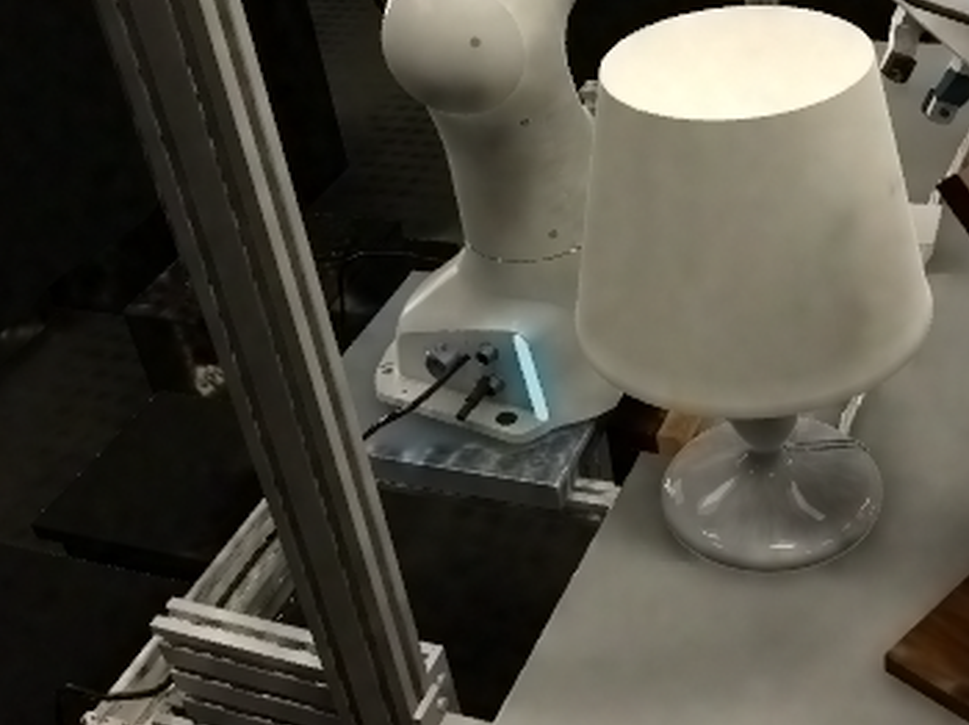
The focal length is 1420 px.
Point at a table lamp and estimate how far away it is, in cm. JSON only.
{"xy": [723, 178], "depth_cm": 65.5}
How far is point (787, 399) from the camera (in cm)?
69.5
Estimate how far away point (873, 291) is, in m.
0.693
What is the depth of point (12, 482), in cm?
241.2
